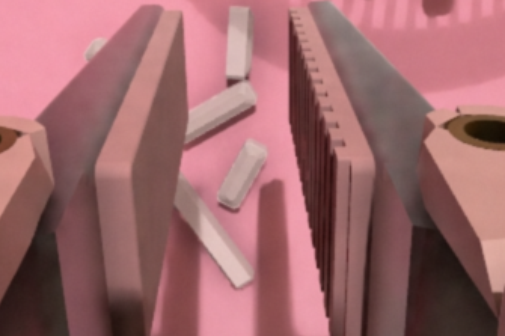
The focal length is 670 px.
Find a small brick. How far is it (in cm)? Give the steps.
Position in the image: (240, 29)
Opposite edges: (237, 79), (242, 7)
Size in pixels = √((242 − 237)² + (79 − 7)²) = 72 px
True size ≈ 2.0 cm
Depth = focal length × true size ÷ size in pixels = 670 × 2.0 ÷ 72 = 18.6 cm
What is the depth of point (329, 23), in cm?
9.3
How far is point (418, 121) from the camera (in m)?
0.06
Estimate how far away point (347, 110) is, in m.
0.07
